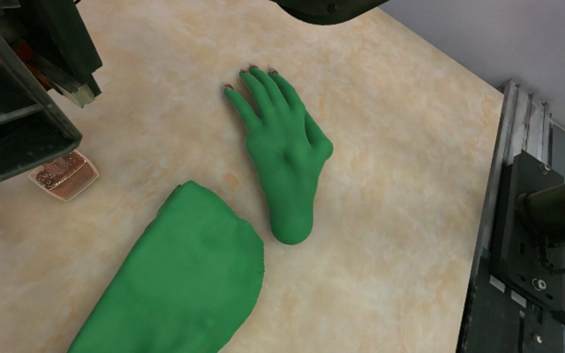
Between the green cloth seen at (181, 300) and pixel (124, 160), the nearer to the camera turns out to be the green cloth seen at (181, 300).
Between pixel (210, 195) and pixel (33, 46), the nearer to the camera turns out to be pixel (33, 46).
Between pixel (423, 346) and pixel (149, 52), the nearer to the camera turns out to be pixel (423, 346).
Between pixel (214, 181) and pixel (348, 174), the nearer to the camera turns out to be pixel (214, 181).
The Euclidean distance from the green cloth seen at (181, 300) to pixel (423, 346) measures 23.2 cm.
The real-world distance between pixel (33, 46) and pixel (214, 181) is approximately 17.4 cm.
